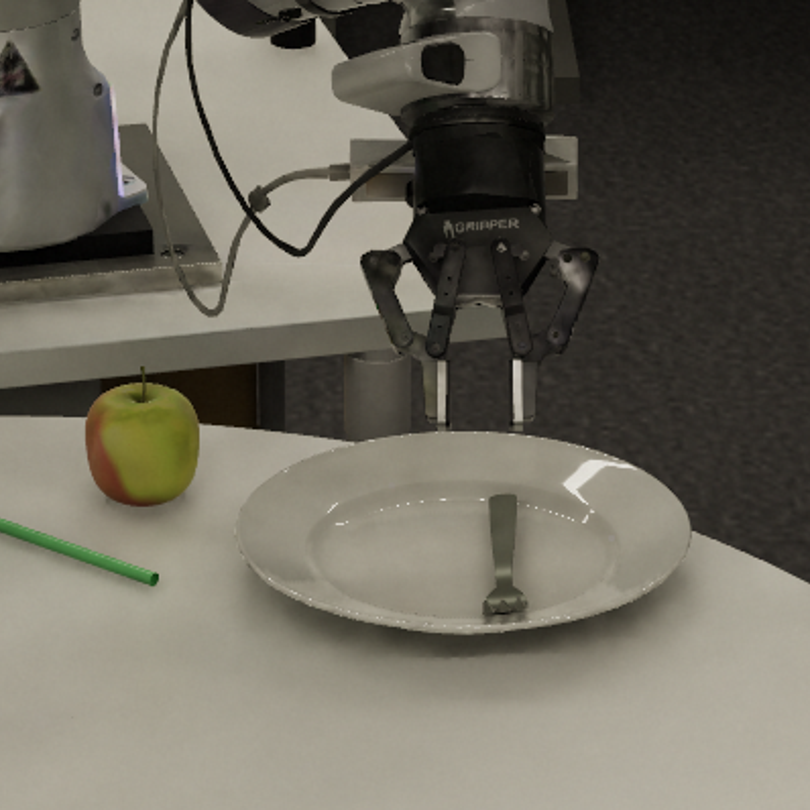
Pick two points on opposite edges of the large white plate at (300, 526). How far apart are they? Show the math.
True size ~ 25.6 cm
Edge pixels: (234, 532), (691, 532)
Size in the image = 691 - 234 = 457 px
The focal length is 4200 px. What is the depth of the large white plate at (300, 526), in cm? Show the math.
Distance = focal length * true size / size in the image = 4200 * 25.6 / 457 = 235.3 cm
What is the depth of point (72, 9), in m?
2.617
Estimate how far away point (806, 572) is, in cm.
402.5
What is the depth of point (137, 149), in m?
2.836
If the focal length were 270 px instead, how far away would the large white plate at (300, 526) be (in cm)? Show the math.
Distance = focal length * true size / size in the image = 270 * 25.6 / 457 = 15.1 cm
